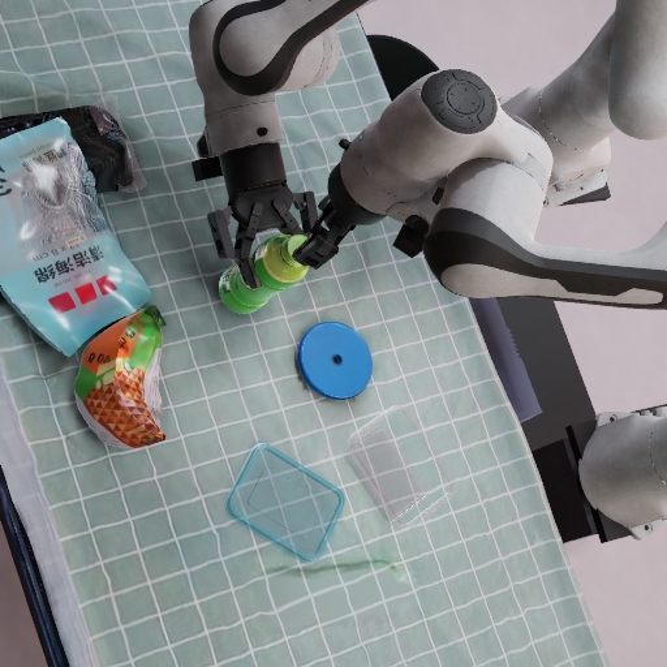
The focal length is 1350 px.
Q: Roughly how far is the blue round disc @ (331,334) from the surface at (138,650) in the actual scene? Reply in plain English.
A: About 49 cm apart.
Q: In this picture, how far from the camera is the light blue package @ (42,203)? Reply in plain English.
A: 164 cm from the camera.
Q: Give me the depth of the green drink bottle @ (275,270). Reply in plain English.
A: Maybe 160 cm.
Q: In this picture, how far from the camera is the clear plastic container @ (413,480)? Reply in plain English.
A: The depth is 179 cm.
